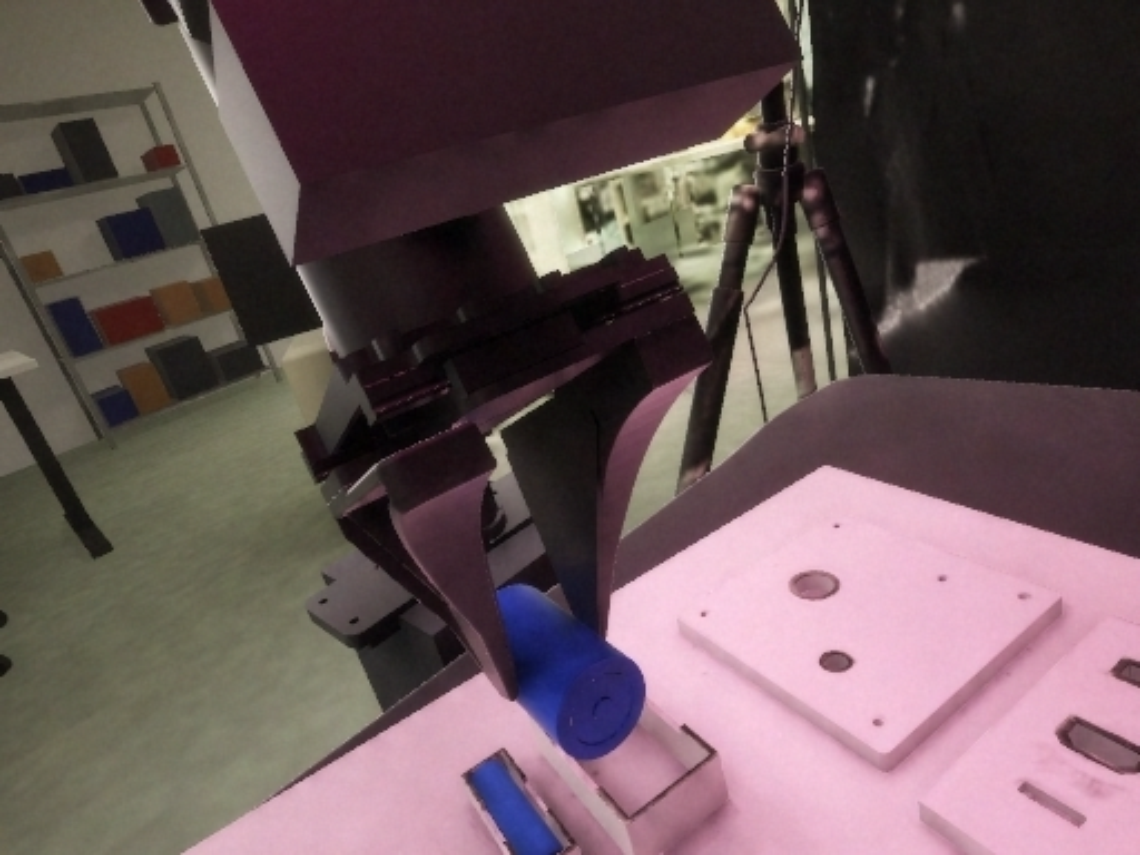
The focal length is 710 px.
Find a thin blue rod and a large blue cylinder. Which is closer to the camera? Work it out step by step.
Thin blue rod: pixel (495, 782), depth ≈ 25.6 cm
Large blue cylinder: pixel (568, 689), depth ≈ 20.0 cm
Depths: 20.0 < 25.6
Answer: large blue cylinder
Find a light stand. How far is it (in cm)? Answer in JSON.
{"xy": [780, 136], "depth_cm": 56.5}
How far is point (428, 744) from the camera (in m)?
0.30
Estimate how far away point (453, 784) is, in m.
0.28
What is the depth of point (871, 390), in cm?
53.2
